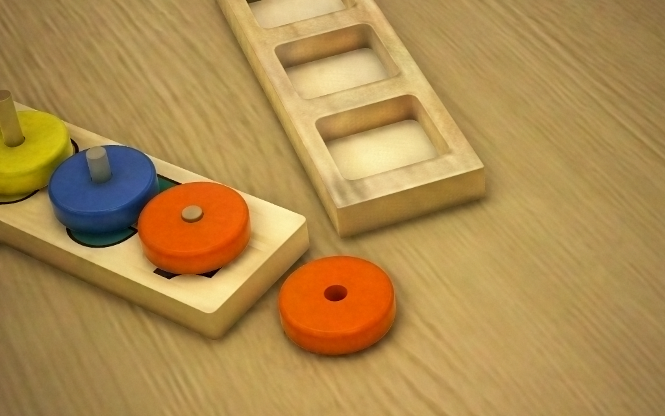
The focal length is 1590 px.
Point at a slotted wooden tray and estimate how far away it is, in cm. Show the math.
Pixel: (406, 158)
Opposite edges: (285, 132), (416, 64)
Size in pixels = √((416 - 285)² + (132 - 64)²) = 148 px
Actual size ≈ 5.6 cm
Distance from the camera = focal length × actual size / size in pixels = 1590 × 5.6 / 148 = 60.2 cm
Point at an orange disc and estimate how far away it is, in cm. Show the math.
Pixel: (222, 237)
Opposite edges: (139, 240), (249, 215)
Size in pixels = √((249 - 139)² + (240 - 215)²) = 113 px
Actual size ≈ 3.7 cm
Distance from the camera = focal length × actual size / size in pixels = 1590 × 3.7 / 113 = 52.1 cm
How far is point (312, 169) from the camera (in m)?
0.559
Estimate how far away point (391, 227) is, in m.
0.546
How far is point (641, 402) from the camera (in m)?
0.476
